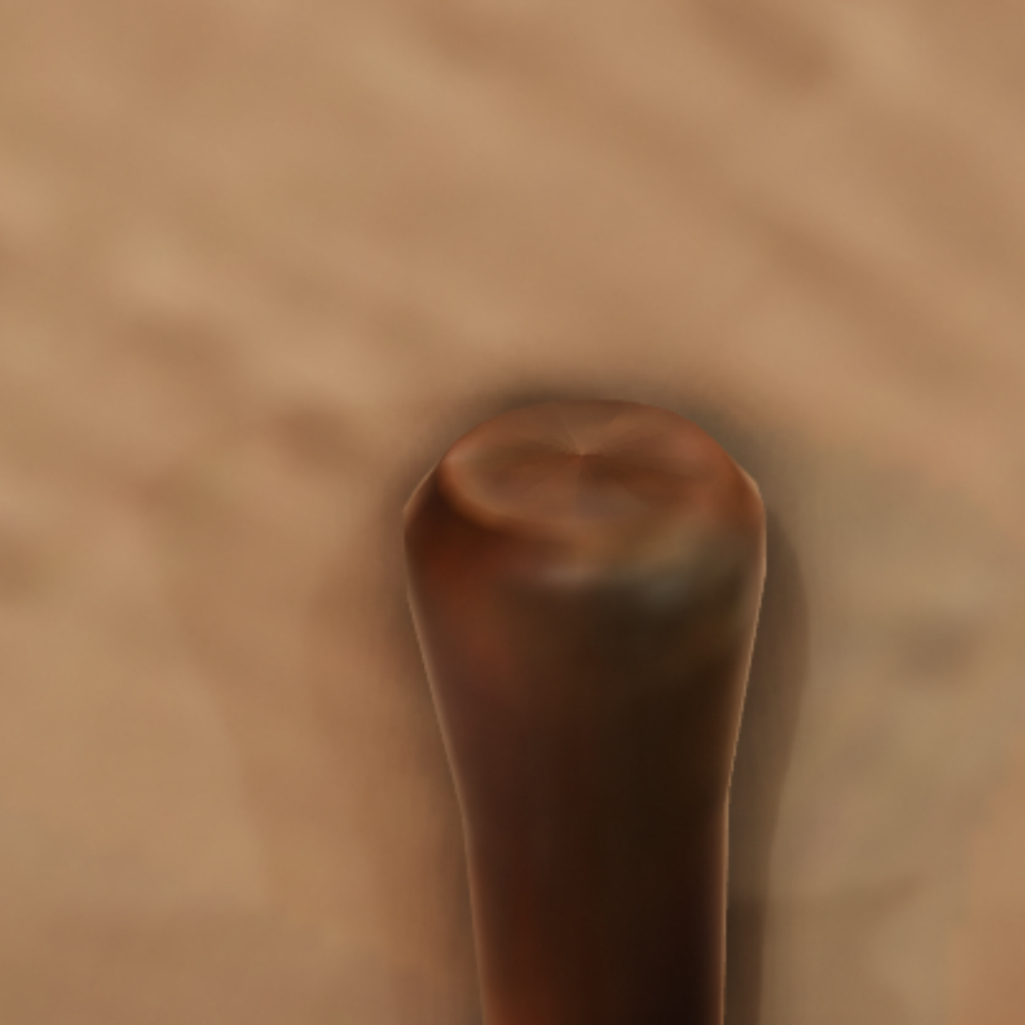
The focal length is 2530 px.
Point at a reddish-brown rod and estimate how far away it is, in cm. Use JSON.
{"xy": [589, 795], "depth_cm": 9.8}
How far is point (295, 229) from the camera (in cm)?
10.3
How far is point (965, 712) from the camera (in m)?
0.111
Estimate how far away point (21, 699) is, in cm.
11.0
